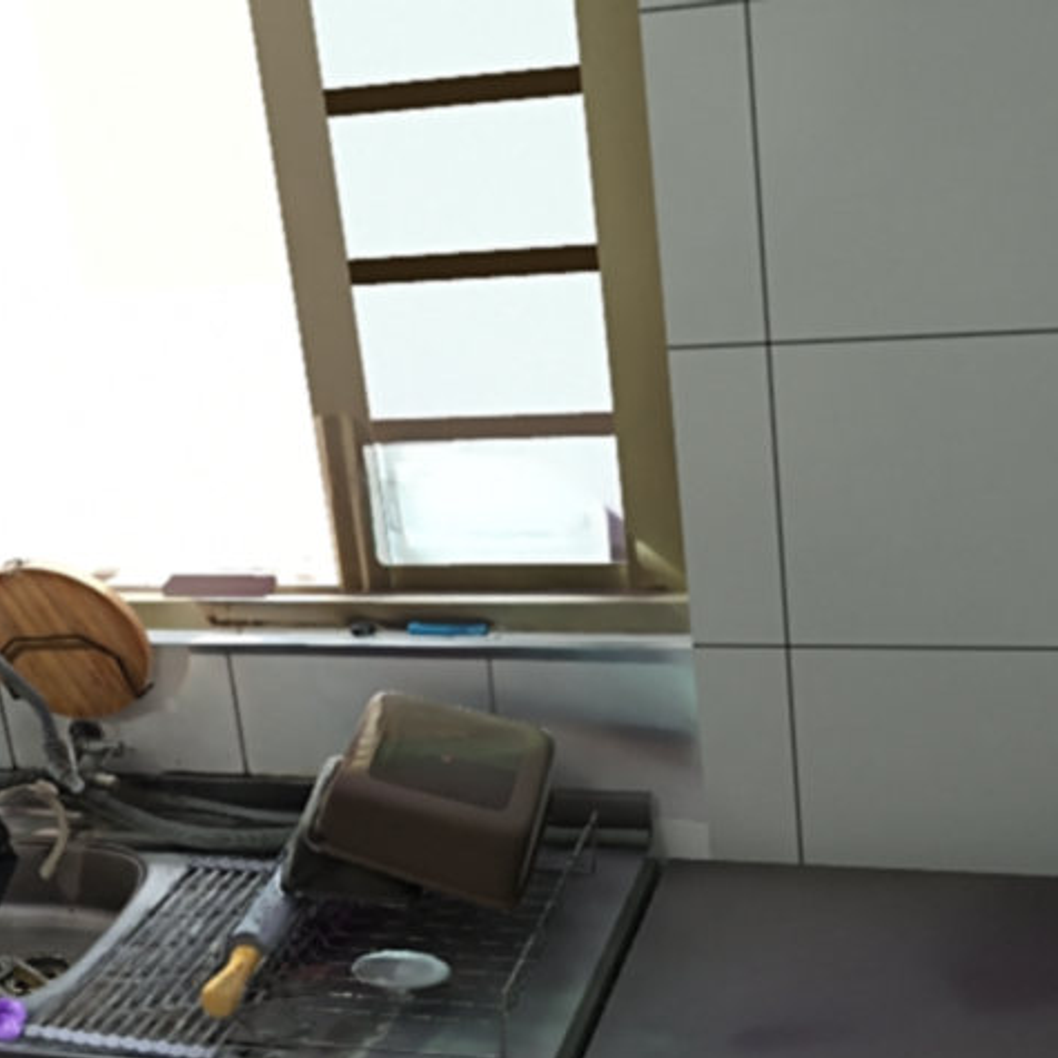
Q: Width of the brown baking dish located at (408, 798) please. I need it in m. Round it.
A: 0.2 m
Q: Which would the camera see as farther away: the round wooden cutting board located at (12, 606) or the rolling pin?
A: The round wooden cutting board
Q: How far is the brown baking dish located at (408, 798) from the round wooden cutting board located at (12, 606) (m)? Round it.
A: 0.6 m
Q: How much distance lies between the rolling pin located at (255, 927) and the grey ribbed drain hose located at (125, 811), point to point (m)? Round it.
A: 0.5 m
